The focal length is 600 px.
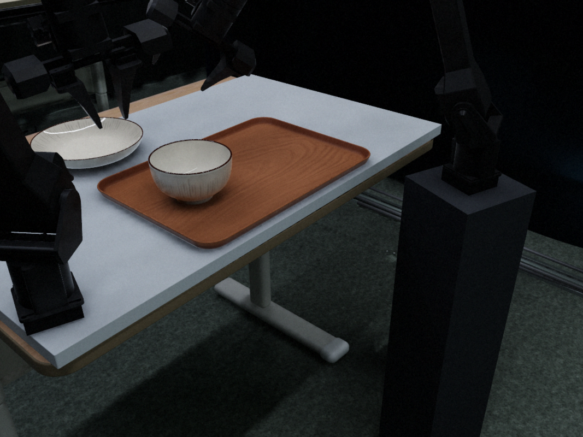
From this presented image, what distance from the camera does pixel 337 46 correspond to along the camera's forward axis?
2.29 metres

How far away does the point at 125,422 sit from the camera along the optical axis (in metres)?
1.33

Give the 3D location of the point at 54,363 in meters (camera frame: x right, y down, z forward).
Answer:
(-0.241, 0.148, 0.613)

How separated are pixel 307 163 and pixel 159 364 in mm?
767

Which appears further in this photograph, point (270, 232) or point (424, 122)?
point (424, 122)

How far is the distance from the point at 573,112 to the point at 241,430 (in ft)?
4.25

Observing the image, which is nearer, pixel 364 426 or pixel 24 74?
pixel 24 74

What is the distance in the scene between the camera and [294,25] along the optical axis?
2444 millimetres

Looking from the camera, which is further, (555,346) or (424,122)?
(555,346)

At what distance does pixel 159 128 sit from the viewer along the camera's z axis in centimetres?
111.3

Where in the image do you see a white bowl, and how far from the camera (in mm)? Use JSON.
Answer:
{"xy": [187, 172], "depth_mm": 904}

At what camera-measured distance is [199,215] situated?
2.729 ft

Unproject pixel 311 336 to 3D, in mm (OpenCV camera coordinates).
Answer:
(50, 299, 1514)

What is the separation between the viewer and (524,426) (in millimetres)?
1314

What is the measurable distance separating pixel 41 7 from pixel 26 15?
5.0 centimetres

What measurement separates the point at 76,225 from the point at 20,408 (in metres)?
0.94

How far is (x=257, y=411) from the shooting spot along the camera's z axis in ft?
4.45

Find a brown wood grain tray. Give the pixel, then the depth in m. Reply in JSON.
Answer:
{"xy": [301, 159], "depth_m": 0.986}

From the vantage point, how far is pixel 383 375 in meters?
1.45
